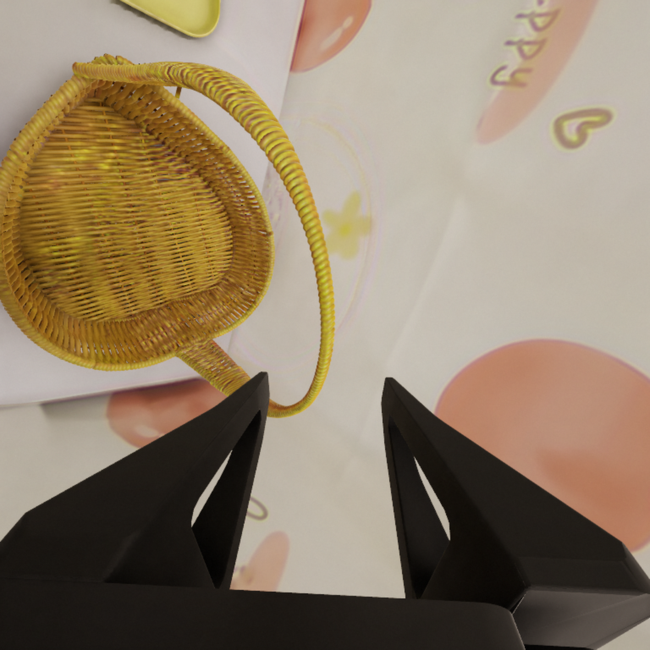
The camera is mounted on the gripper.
**How much do I need to move up or down, in my own frame, to center the gripper on the yellow wicker handbasket located at (46, 156) (m)? Return JSON. Count up as positive.**
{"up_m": 0.079}

**Looking down from my wrist, is the surface at (181, 228) off to my left? Return JSON.**
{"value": true}

**what's the side-to-side gap from the fingers to the surface at (227, 122)
Report lengths in m. Return JSON. Use signs: + is right.**
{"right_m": -0.124}

**How far forward, along the gripper's axis, is the yellow wicker handbasket located at (46, 156) from the tips of the jaws (m)? Return JSON.**
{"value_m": 0.189}

**Sideways adjustment for the yellow wicker handbasket located at (46, 156) (m)? Return JSON. Positive means right.**
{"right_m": -0.243}

**how far the surface at (209, 82) from gripper fingers
Report lengths in m. Return JSON.**
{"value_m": 0.151}

**how far do I still have to push forward to be even with the surface at (227, 122)
Report lengths in m. Return JSON.**
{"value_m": 0.320}

